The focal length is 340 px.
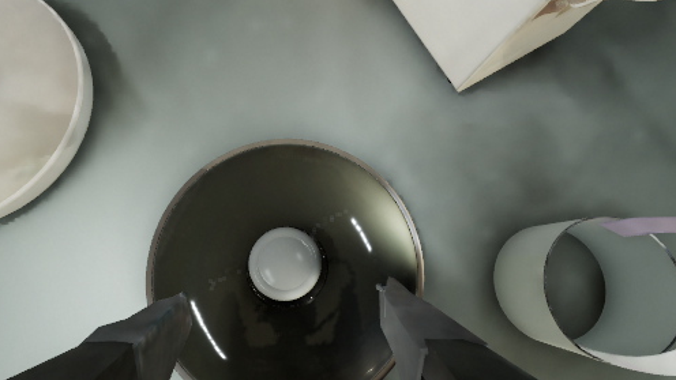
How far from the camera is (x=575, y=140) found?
18.8 centimetres

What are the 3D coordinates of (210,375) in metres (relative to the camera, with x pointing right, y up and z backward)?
(-0.049, -0.072, -0.125)

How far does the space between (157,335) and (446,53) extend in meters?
0.167

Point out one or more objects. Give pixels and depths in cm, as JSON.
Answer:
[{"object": "biscuit cutter", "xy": [631, 315], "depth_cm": 15.6}]

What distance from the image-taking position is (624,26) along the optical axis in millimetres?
207

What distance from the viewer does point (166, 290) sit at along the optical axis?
131 mm

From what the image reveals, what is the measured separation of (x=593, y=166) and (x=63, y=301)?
264 mm

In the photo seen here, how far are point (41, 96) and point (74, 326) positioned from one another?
0.326ft

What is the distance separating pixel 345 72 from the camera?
0.181 meters

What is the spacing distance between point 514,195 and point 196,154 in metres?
0.159

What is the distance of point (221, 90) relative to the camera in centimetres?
17.1

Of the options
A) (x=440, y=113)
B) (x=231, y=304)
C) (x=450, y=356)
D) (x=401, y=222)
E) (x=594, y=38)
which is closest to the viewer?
(x=450, y=356)

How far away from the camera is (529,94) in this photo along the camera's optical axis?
0.191 metres

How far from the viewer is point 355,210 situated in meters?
0.149

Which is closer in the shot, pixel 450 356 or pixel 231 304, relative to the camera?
pixel 450 356

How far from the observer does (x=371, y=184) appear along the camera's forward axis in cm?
15.6

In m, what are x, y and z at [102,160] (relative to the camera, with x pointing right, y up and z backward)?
(-0.115, 0.014, -0.156)

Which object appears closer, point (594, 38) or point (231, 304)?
point (231, 304)
